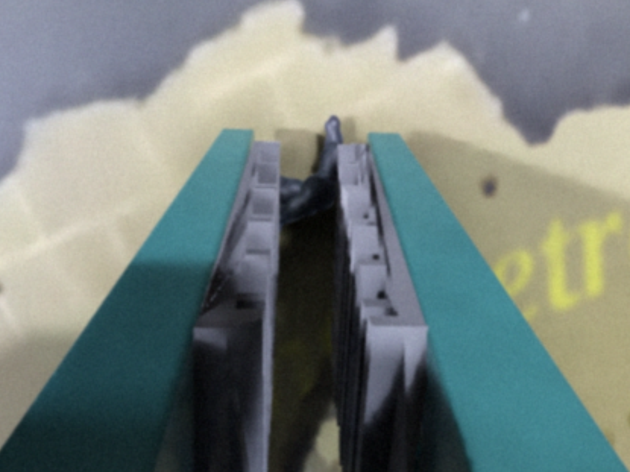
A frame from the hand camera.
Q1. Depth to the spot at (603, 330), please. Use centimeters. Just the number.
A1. 9.4

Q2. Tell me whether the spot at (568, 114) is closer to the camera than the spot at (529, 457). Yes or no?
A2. No.

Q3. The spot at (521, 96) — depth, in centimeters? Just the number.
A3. 8.6

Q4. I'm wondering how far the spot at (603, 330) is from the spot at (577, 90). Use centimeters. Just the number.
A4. 3.6

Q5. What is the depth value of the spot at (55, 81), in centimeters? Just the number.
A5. 8.4

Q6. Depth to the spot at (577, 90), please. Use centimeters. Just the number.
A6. 8.6

